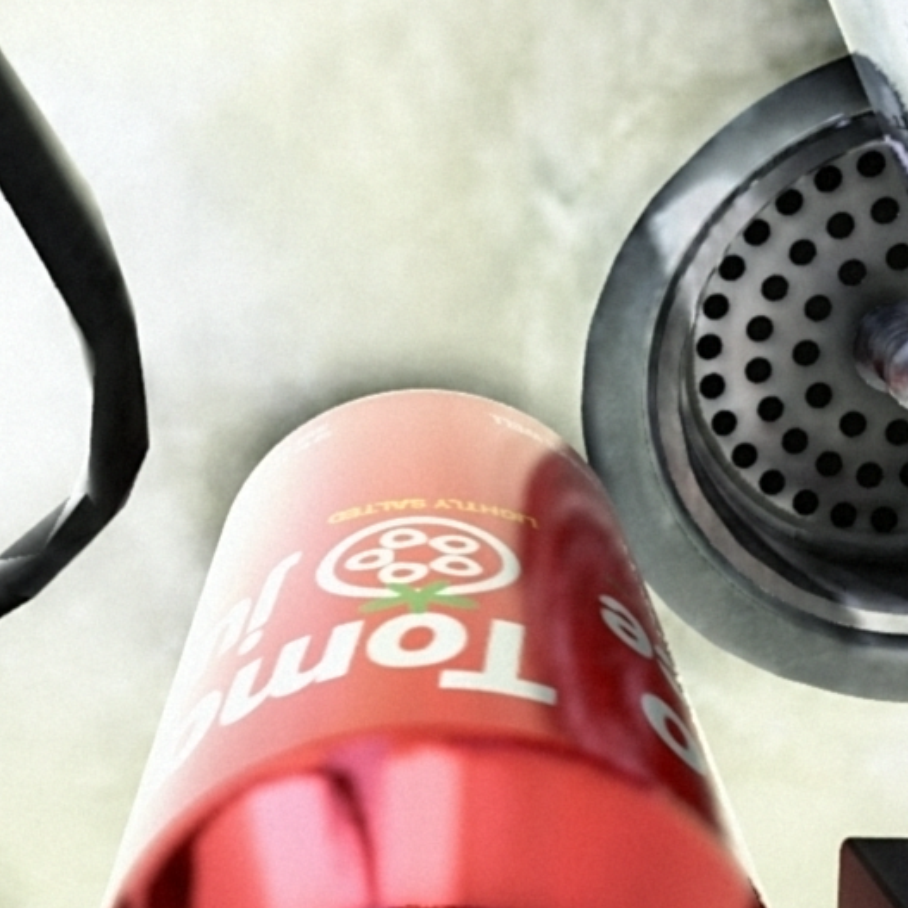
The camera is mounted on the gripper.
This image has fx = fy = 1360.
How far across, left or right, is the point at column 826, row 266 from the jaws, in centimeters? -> Right by 7.3 centimeters.
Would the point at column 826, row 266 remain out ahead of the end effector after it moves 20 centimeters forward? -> No.
